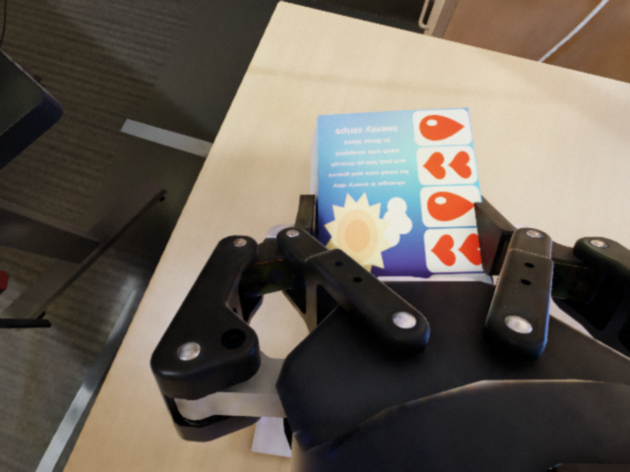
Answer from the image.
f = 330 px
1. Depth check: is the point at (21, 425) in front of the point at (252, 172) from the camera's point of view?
nope
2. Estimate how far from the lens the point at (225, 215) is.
approx. 9.6 in
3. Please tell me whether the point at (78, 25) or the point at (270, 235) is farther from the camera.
the point at (78, 25)
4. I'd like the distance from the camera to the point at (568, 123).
approx. 10.1 in
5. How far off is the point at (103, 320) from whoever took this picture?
approx. 37.9 in
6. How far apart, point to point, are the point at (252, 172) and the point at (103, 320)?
approx. 37.8 in
